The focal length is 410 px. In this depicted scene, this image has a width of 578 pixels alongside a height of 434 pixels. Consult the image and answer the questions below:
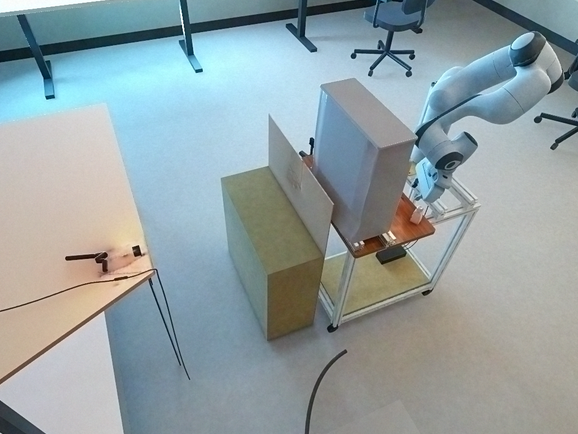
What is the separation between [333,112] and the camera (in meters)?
1.409

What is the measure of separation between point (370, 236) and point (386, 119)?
0.447m

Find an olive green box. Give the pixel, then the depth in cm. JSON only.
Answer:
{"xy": [286, 239], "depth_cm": 179.0}

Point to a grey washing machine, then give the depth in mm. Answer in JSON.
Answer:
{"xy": [373, 175], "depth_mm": 1302}

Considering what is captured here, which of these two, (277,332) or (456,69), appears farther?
(277,332)

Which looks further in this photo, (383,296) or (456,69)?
(383,296)

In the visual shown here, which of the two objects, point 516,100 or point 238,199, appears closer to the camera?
point 516,100

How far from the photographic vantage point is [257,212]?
1.894 m

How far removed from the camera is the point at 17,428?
1.313 m

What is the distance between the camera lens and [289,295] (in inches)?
72.86

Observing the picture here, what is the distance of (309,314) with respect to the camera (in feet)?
6.785

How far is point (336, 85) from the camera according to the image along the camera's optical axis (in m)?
1.447

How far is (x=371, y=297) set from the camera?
2141 mm

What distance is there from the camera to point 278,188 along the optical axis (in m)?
2.008

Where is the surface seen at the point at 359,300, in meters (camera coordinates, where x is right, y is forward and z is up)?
(0.359, 2.124, -0.429)

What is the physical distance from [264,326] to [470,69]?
4.664ft

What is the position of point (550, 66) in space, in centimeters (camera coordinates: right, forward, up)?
(81.1, 131.2, 46.8)

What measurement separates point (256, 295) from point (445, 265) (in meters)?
0.968

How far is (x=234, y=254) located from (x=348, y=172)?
3.504ft
